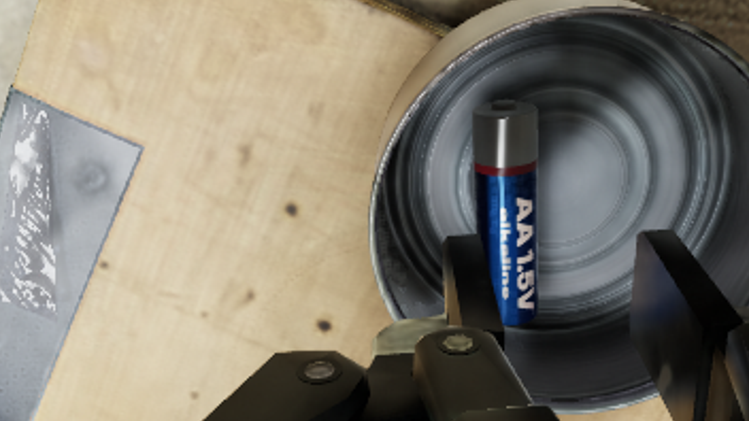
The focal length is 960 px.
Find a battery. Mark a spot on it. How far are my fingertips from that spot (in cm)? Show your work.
Where the fingertips would meet: pixel (555, 282), depth ≈ 17.3 cm
Battery: pixel (494, 209), depth ≈ 20.8 cm
Forward = object depth - fingertip depth = 20.8 - 17.3 = 3.5 cm
Right of the fingertips ≈ -0.7 cm
Down from the fingertips ≈ -1.6 cm
Straight-line distance = √(forward² + right² + down²) = √(3.5² + (-0.7)² + (-1.6)²) = 3.9 cm
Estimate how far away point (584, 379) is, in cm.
21.7
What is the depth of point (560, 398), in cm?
21.1
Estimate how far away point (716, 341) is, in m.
0.135
